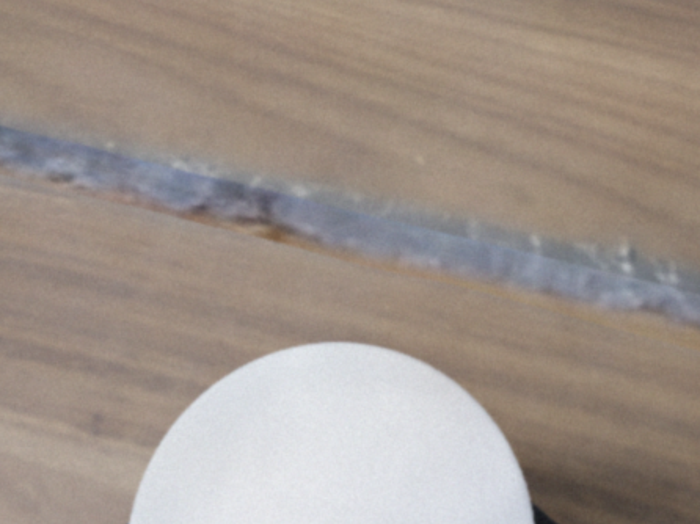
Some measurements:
Could you figure out which of the spot at pixel (485, 366) and the spot at pixel (663, 207) is farther away?
Of the spot at pixel (485, 366) and the spot at pixel (663, 207), the more distant from the viewpoint is the spot at pixel (663, 207).
Could you figure out which of the spot at pixel (339, 127) and the spot at pixel (65, 325) is farther away?
Of the spot at pixel (339, 127) and the spot at pixel (65, 325), the more distant from the viewpoint is the spot at pixel (339, 127).
Could you figure out which of the spot at pixel (109, 471) and the spot at pixel (29, 190) is farther away?
Of the spot at pixel (109, 471) and the spot at pixel (29, 190), the more distant from the viewpoint is the spot at pixel (29, 190).
Find the distance between the spot at pixel (259, 333) and the camera. (Unit: inches) Round it.
The depth of the spot at pixel (259, 333) is 7 inches.
